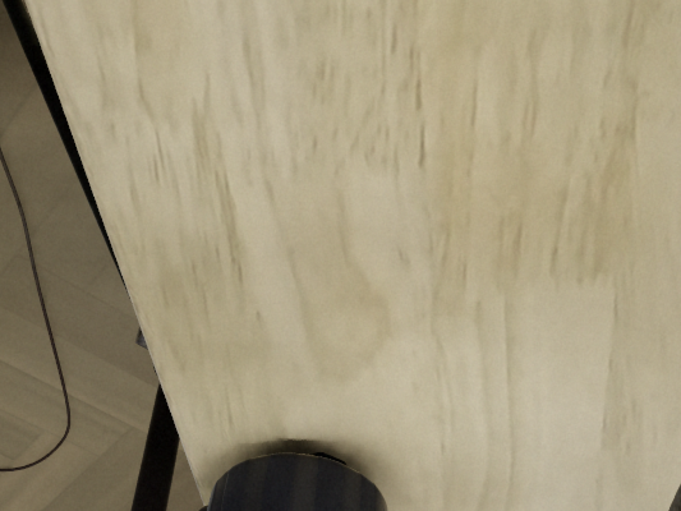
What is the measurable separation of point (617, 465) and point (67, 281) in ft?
3.162

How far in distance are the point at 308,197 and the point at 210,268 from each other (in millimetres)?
38

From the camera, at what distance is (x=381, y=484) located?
1.030ft

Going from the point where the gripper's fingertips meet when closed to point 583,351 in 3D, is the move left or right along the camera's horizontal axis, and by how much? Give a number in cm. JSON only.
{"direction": "right", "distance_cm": 7.4}

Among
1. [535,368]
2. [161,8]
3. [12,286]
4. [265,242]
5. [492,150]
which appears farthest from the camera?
[12,286]

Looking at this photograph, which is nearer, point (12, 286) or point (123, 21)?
point (123, 21)

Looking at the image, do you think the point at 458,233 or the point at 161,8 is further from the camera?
the point at 458,233

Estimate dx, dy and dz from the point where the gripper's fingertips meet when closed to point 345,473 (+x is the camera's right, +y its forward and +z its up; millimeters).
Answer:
(3, 161, -45)

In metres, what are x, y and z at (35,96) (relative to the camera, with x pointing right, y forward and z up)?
(-0.333, 0.988, 0.174)

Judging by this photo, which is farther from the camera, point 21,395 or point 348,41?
point 21,395

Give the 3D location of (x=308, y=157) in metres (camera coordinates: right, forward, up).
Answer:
(-0.008, 0.228, 0.025)

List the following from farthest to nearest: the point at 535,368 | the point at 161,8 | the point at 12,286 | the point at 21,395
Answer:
the point at 21,395, the point at 12,286, the point at 535,368, the point at 161,8

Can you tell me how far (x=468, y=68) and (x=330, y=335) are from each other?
9.4cm

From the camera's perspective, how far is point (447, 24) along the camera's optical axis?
0.672 ft

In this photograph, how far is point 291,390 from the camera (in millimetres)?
284

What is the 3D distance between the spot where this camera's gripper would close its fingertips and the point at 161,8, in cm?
11.8

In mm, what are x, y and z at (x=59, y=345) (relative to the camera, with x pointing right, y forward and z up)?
(-383, 1234, -123)

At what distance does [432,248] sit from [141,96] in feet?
0.283

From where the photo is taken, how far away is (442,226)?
0.241m

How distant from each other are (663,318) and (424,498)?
0.109 meters

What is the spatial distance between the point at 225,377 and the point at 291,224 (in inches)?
2.54

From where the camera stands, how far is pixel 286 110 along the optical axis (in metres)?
0.220

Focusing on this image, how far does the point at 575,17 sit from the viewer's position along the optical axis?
0.203 meters

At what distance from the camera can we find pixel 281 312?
26.3 cm

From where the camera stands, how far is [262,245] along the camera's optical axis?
0.810 ft

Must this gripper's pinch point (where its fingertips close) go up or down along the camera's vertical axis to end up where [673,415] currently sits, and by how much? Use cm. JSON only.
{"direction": "down", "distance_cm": 2.7}

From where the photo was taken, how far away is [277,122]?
22.2 cm
